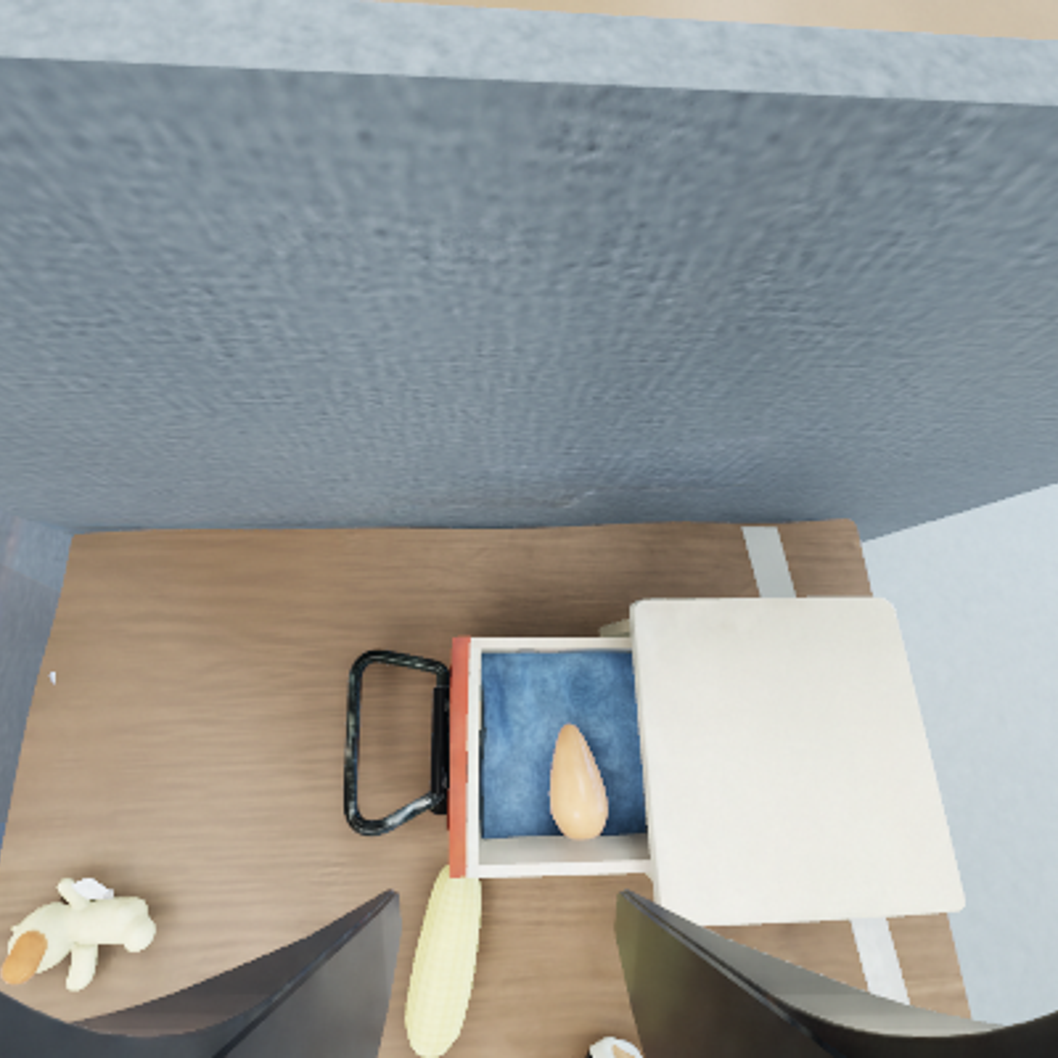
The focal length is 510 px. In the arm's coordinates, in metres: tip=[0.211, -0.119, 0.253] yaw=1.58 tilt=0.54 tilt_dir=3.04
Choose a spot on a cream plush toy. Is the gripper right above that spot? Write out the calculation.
Cream plush toy: at (56, 940)
Going straight down, the gripper lands at: (474, 744)
Error right in the image ≈ -0.231 m
Error up in the image ≈ -0.097 m
Image right, in the arm's axes = (cos(yaw), sin(yaw)) = (cos(1.58), sin(1.58)) = (-0.009, 1.000)
Image up, in the arm's axes = (-sin(yaw), cos(yaw)) = (-1.000, -0.009)
Move = error right × image right + error up × image up = -0.231 × (-0.009, 1.000) + (-0.097) × (-1.000, -0.009) = (0.099, -0.230) m
New position = tip + move = (0.211, -0.119) + (0.099, -0.230) = (0.310, -0.349) m
Distance to move = √(0.099² + (-0.230)²) = 0.250 m
Lined up (within 0.02 m)? 0.250 ≥ 0.02, so no
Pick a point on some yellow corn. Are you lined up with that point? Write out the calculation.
Yellow corn: at (445, 921)
Going straight down, the gripper lands at: (474, 744)
Error right in the image ≈ -0.016 m
Error up in the image ≈ -0.090 m
Image right, in the arm's axes = (cos(yaw), sin(yaw)) = (cos(1.58), sin(1.58)) = (-0.009, 1.000)
Image up, in the arm's axes = (-sin(yaw), cos(yaw)) = (-1.000, -0.009)
Move = error right × image right + error up × image up = -0.016 × (-0.009, 1.000) + (-0.090) × (-1.000, -0.009) = (0.090, -0.015) m
New position = tip + move = (0.211, -0.119) + (0.090, -0.015) = (0.301, -0.134) m
Distance to move = √(0.090² + (-0.015)²) = 0.091 m
Lined up (within 0.02 m)? 0.091 ≥ 0.02, so no
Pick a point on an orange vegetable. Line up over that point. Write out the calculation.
Orange vegetable: at (569, 771)
Going straight down, the gripper lands at: (474, 744)
Error right in the image ≈ 0.049 m
Error up in the image ≈ -0.003 m
Image right, in the arm's axes = (cos(yaw), sin(yaw)) = (cos(1.58), sin(1.58)) = (-0.009, 1.000)
Image up, in the arm's axes = (-sin(yaw), cos(yaw)) = (-1.000, -0.009)
Move = error right × image right + error up × image up = 0.049 × (-0.009, 1.000) + (-0.003) × (-1.000, -0.009) = (0.003, 0.049) m
New position = tip + move = (0.211, -0.119) + (0.003, 0.049) = (0.214, -0.070) m
Distance to move = √(0.003² + 0.049²) = 0.049 m
Lined up already (within 0.02 m)? 0.049 ≥ 0.02, so no
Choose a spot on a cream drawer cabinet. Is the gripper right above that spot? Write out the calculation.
Cream drawer cabinet: at (805, 792)
Going straight down, the gripper lands at: (474, 744)
Error right in the image ≈ 0.162 m
Error up in the image ≈ -0.009 m
Image right, in the arm's axes = (cos(yaw), sin(yaw)) = (cos(1.58), sin(1.58)) = (-0.009, 1.000)
Image up, in the arm's axes = (-sin(yaw), cos(yaw)) = (-1.000, -0.009)
Move = error right × image right + error up × image up = 0.162 × (-0.009, 1.000) + (-0.009) × (-1.000, -0.009) = (0.008, 0.162) m
New position = tip + move = (0.211, -0.119) + (0.008, 0.162) = (0.219, 0.043) m
Distance to move = √(0.008² + 0.162²) = 0.162 m
Lined up (within 0.02 m)? 0.162 ≥ 0.02, so no
